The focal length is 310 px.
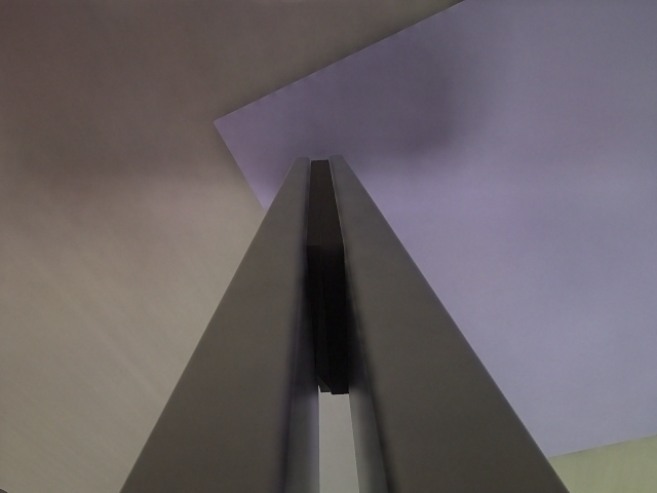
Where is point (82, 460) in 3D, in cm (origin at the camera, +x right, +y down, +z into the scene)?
(-16.6, 14.5, 20.8)

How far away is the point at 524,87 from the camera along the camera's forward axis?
10.8 cm

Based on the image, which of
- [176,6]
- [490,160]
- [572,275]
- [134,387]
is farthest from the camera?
[134,387]

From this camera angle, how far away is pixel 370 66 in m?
0.10

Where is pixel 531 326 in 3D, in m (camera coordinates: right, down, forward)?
(0.106, 0.042, 0.161)

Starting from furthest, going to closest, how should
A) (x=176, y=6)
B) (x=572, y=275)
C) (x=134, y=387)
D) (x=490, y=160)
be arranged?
(x=134, y=387), (x=572, y=275), (x=490, y=160), (x=176, y=6)

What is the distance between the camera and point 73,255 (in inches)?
5.34

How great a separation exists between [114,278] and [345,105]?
0.13m

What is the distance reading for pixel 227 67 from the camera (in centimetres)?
10.5

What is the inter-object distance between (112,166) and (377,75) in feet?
0.34

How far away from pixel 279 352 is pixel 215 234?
121 mm

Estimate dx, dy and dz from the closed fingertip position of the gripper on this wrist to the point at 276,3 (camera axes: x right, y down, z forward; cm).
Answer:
(-1.5, -6.5, 0.7)

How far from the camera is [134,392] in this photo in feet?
0.58

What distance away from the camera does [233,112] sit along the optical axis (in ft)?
0.36

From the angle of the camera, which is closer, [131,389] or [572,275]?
[572,275]

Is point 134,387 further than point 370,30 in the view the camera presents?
Yes

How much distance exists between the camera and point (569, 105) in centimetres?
11.1

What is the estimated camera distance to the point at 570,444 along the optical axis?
0.697 ft

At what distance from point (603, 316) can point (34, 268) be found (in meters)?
0.28

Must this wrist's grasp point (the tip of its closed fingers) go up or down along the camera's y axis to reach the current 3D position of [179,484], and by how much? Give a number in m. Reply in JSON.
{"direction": "down", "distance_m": 0.023}

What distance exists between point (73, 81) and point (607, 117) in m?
0.19

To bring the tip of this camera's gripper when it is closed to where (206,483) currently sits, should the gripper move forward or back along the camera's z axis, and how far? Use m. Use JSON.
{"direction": "back", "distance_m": 0.075}

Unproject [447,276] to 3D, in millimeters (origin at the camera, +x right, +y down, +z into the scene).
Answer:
(56, 14, 145)

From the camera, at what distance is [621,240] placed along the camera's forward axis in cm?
13.9

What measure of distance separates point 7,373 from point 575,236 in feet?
0.97

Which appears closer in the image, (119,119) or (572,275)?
(119,119)

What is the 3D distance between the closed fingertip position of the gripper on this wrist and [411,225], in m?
0.06
